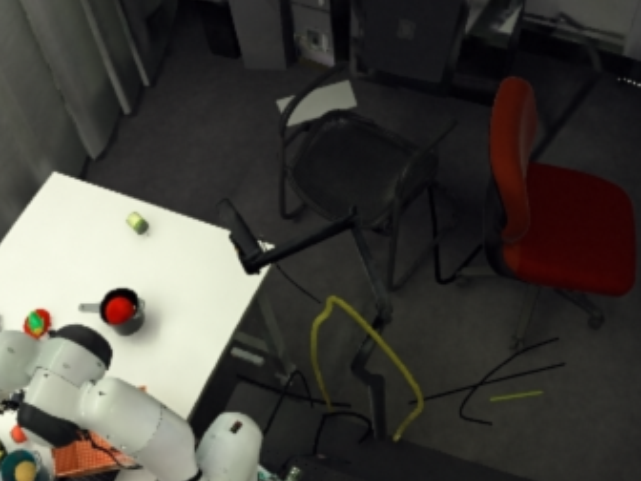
> From the camera, how far is the black office chair located at [384, 178] in feet?
7.7
> From this vantage point, how far off is pixel [168, 168] in feet?
10.1
> What is the depth value of the black pot located at [92, 308] in feet?
5.5
> How far is pixel [580, 388] from where the picture was taken in feet?
7.3
